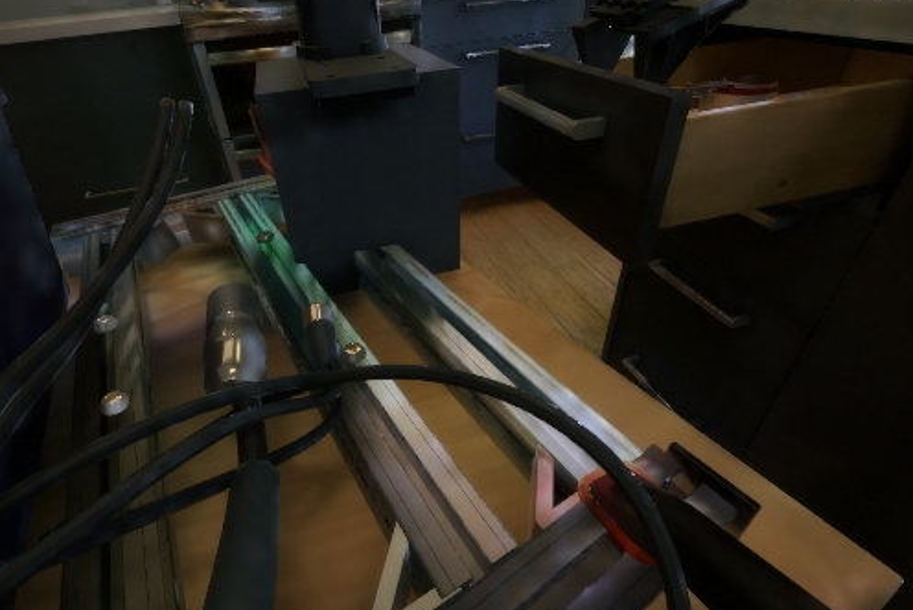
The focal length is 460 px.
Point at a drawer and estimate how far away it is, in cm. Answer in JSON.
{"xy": [737, 330], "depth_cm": 67.5}
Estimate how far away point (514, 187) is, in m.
2.072
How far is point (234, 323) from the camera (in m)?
0.225
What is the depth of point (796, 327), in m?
0.588
